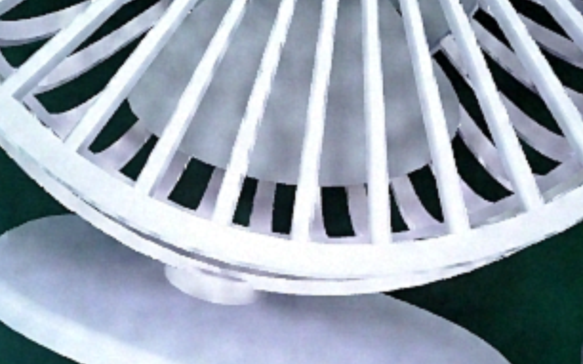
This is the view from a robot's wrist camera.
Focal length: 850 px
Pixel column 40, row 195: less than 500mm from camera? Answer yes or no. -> Yes.
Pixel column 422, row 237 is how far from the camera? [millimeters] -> It's about 135mm away.
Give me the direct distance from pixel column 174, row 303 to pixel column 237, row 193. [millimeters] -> Looks like 45mm.
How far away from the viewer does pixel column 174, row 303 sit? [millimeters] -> Somewhere near 153mm.
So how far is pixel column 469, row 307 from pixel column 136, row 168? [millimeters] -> Roughly 89mm.
